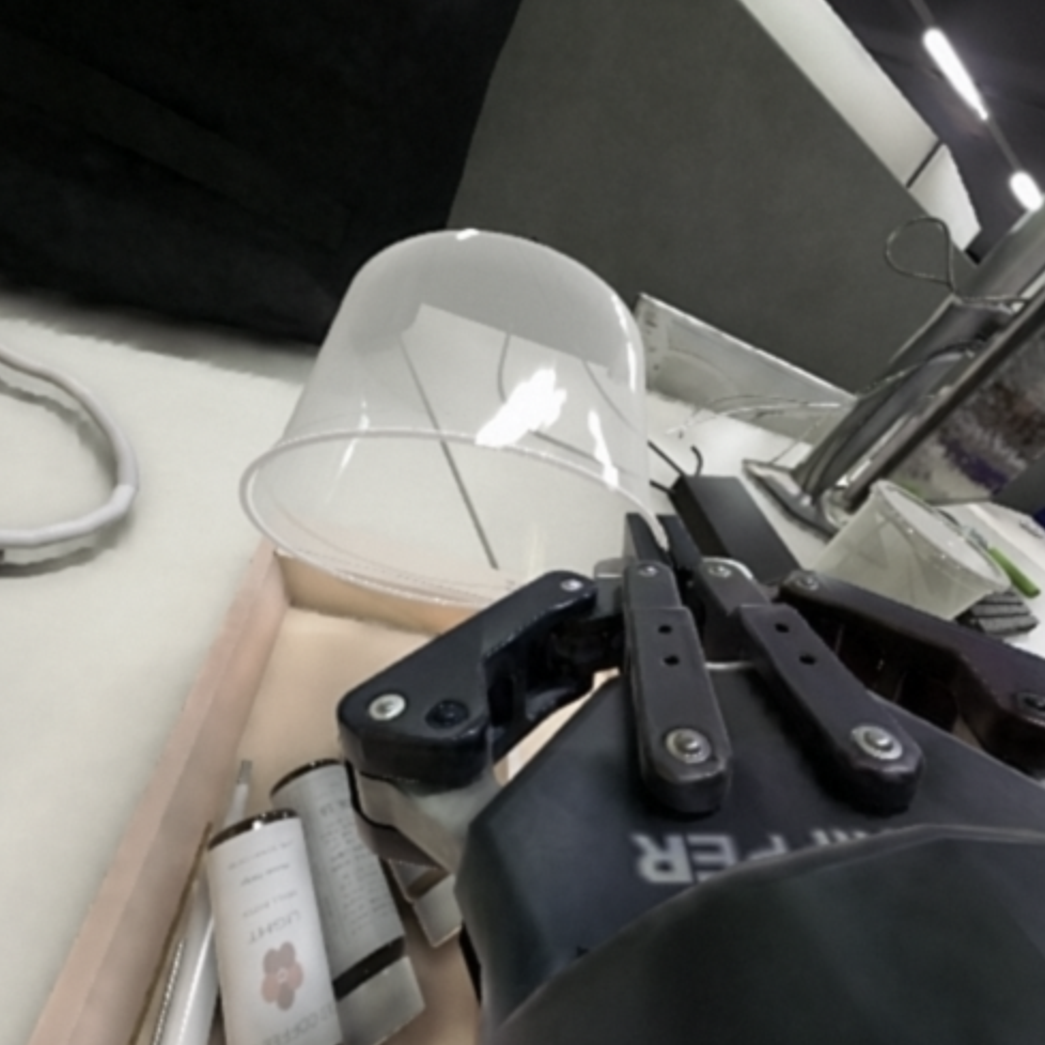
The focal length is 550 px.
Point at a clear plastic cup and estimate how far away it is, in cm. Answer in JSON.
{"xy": [428, 432], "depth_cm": 10.6}
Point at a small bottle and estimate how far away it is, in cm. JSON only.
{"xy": [298, 994], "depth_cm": 13.7}
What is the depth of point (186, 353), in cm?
34.7
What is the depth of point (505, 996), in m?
0.051
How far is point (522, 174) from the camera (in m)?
0.577
